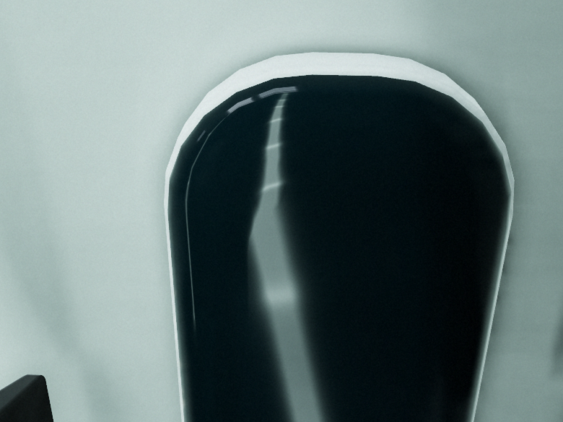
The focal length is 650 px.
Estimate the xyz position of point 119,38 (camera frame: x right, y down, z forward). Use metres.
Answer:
(-0.023, -0.024, 0.091)

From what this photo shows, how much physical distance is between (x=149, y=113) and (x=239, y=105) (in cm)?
2.0

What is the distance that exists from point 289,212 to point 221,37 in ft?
0.088

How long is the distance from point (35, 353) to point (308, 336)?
0.180 ft

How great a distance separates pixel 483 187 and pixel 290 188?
2.5 centimetres

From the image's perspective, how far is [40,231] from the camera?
0.349 feet

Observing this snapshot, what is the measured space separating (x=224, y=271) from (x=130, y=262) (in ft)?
0.083

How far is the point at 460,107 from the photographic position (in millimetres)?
82

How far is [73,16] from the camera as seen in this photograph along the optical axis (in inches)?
3.54

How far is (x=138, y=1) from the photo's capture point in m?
0.089

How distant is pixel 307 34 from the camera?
0.294 feet

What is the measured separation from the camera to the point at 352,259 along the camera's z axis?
0.287 feet

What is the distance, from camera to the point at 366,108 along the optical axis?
0.080 m

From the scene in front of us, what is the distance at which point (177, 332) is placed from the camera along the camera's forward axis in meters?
0.100

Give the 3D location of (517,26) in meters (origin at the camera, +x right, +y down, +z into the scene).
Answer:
(0.032, -0.025, 0.088)

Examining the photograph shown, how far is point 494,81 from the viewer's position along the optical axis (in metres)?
0.091

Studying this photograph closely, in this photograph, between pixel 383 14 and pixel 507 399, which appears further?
pixel 507 399

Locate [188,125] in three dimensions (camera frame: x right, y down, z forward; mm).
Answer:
(-13, -12, 87)

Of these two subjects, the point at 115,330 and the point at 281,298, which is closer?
the point at 281,298

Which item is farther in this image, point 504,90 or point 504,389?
point 504,389

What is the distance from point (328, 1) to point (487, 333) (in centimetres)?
5.4
